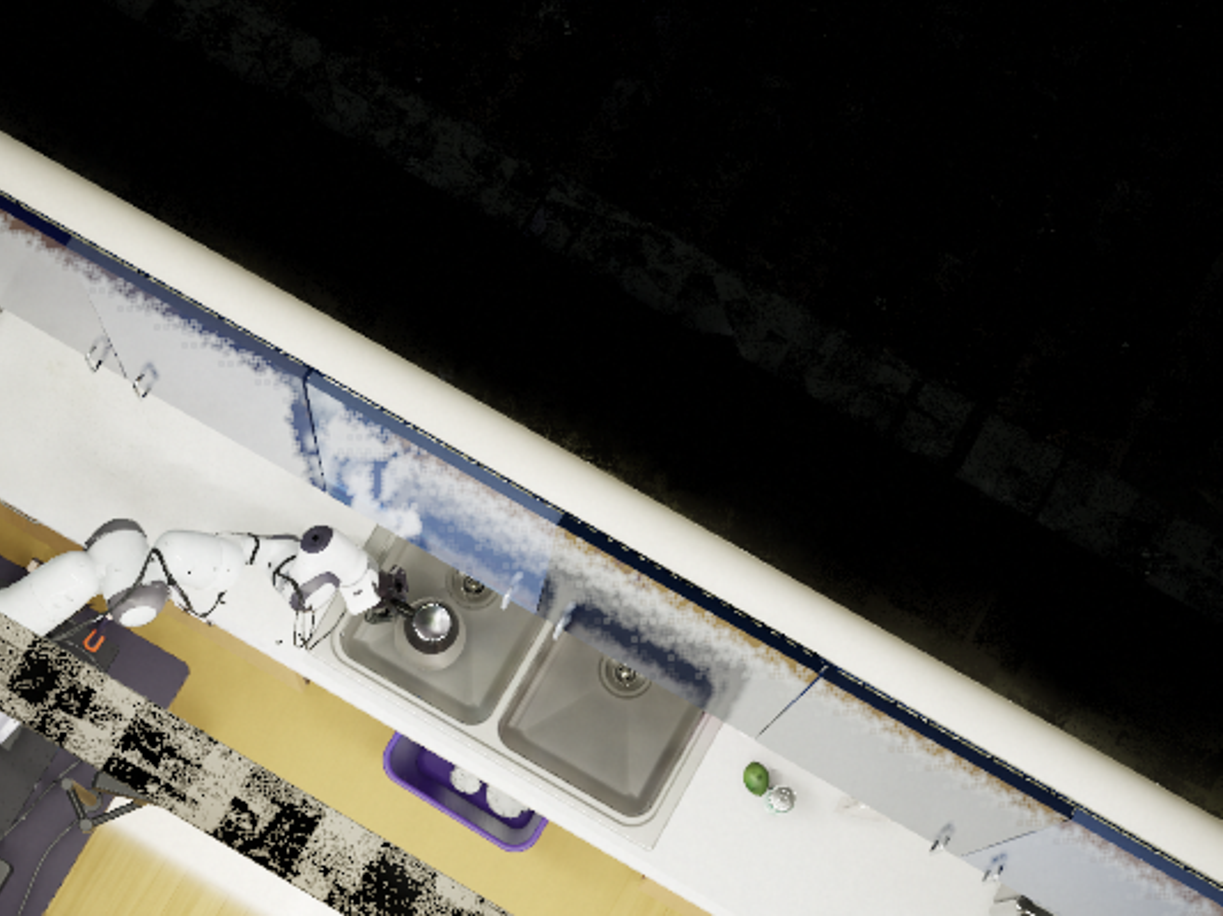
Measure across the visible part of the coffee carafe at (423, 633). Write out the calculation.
True size ≈ 14.8 cm
Edge pixels: (394, 635), (465, 631)
Size in the image = sqrt((465 - 394)^2 + (635 - 631)^2) = 71 px
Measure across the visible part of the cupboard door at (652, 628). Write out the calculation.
True size ≈ 45.4 cm
Edge pixels: (548, 569), (786, 704)
Size in the image = sqrt((786 - 548)^2 + (704 - 569)^2) = 274 px
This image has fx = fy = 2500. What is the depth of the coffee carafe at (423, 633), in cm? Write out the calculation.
Depth = focal length * true size / size in the image = 2500 * 14.8 / 71 = 521.1 cm
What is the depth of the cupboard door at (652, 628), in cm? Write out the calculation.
Depth = focal length * true size / size in the image = 2500 * 45.4 / 274 = 414.2 cm
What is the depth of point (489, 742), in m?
5.161
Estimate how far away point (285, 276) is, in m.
3.539
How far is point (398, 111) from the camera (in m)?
3.598
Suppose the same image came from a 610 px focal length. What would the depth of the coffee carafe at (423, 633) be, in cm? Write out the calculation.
Depth = focal length * true size / size in the image = 610 * 14.8 / 71 = 127.2 cm
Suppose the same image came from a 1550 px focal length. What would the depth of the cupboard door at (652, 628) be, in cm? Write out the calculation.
Depth = focal length * true size / size in the image = 1550 * 45.4 / 274 = 256.8 cm
